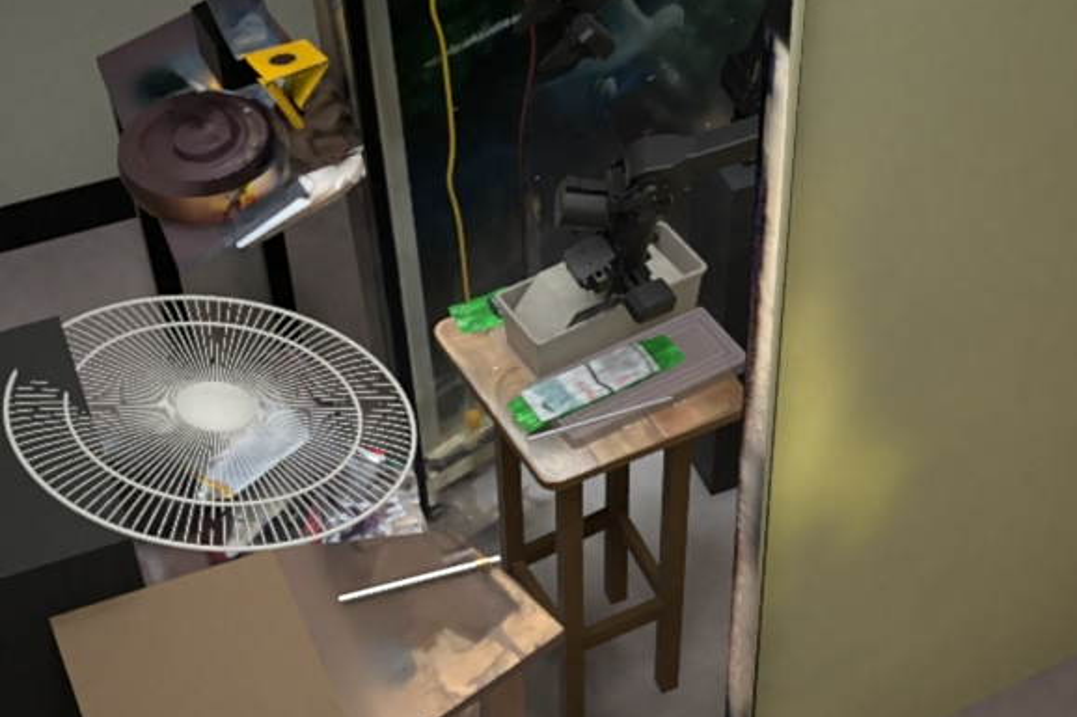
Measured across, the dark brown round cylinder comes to 0.7 ft.
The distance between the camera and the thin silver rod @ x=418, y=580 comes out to 7.3 ft.
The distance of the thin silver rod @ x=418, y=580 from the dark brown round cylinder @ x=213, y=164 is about 2.3 ft.
